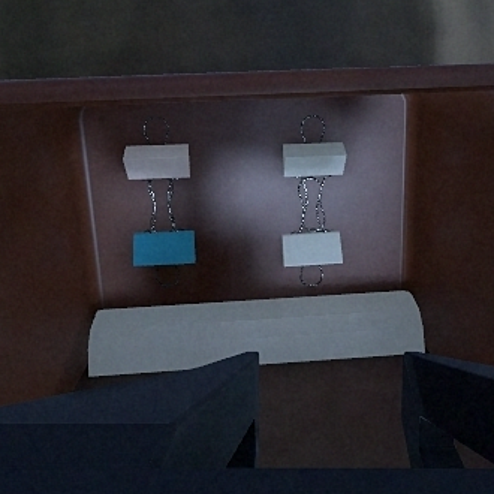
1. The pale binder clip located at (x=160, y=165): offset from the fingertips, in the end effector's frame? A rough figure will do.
Left by 5 centimetres / up by 3 centimetres / forward by 8 centimetres
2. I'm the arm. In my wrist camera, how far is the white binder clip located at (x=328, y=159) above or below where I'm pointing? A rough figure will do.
Up by 3 centimetres
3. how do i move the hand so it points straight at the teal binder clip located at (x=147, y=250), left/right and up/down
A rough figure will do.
Left by 5 centimetres / up by 0 centimetres
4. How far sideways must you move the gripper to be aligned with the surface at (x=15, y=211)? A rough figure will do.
Left by 8 centimetres
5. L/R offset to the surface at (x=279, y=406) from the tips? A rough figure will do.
Left by 1 centimetre
